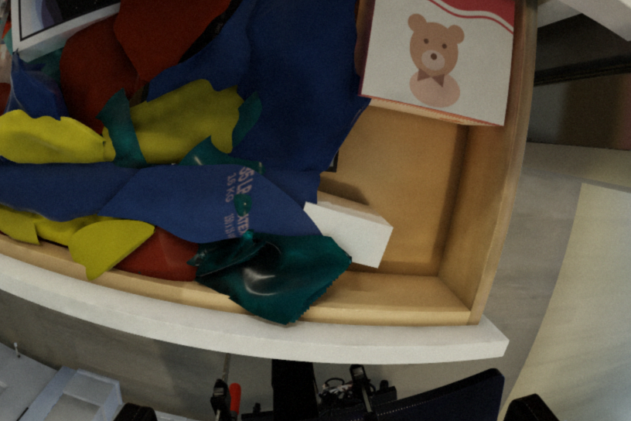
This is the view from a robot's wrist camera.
Prompt: Describe the move, relative to the hand, that would put the fingertips at the yellow strip at [186, 126]. [inches] Digits only. Use signs: + is left and down and forward.
Response: (4.0, -3.3, 6.9)

Prompt: Describe the move, relative to the hand, that would put the fingertips at point [106, 149]. [inches] Digits only. Count left and down and forward as positive.
Response: (6.5, -2.7, 6.5)

Prompt: Describe the move, relative to the hand, that would put the fingertips at the small white box at [346, 214]. [inches] Digits only. Use signs: + is left and down and forward.
Response: (-0.7, -0.6, 7.6)

Prompt: Describe the move, relative to the hand, that would put the fingertips at the red sheet at [155, 1]. [inches] Digits only. Count left and down and forward as positive.
Response: (5.2, -7.3, 6.8)

Prompt: Describe the move, relative to the hand, that would put the fingertips at the white picture box at [39, 28]. [inches] Digits only. Use signs: + is left and down and forward.
Response: (9.7, -7.0, 6.2)

Prompt: Describe the move, relative to the hand, that would put the fingertips at point [603, 138]. [inches] Digits only. Count left and down and forward as positive.
Response: (-9.6, -3.1, 6.4)

